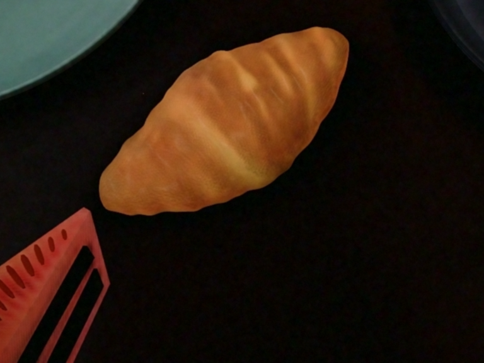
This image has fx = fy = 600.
Would the croissant go between two walls 2.9 centimeters apart?
Answer:
no
the depth at the croissant? Report lengths in cm.
Answer:
28.5
What would a ruler say the croissant is, lengthwise? Report lengths in cm.
Answer:
12.2
